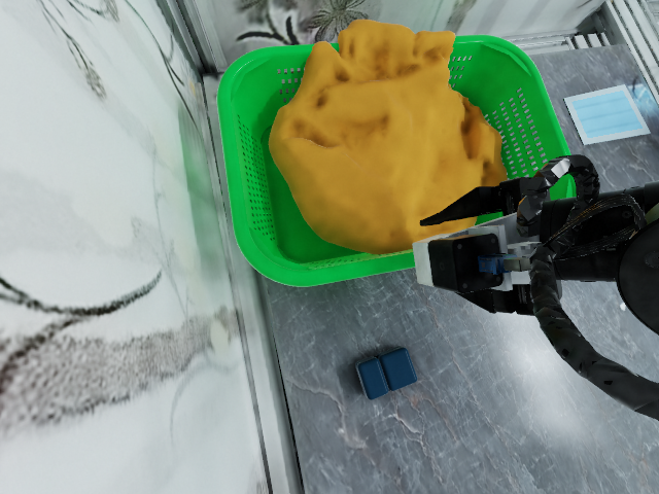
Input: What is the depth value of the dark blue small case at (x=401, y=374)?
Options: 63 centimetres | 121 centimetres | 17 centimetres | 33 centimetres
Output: 33 centimetres
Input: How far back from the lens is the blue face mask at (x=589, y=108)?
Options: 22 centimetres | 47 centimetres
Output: 47 centimetres
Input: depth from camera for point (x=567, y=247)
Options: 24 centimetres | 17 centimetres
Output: 17 centimetres
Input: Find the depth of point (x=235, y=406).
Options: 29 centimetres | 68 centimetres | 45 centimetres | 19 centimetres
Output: 29 centimetres
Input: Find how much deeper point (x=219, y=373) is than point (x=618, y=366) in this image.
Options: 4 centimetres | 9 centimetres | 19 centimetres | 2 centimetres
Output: 19 centimetres
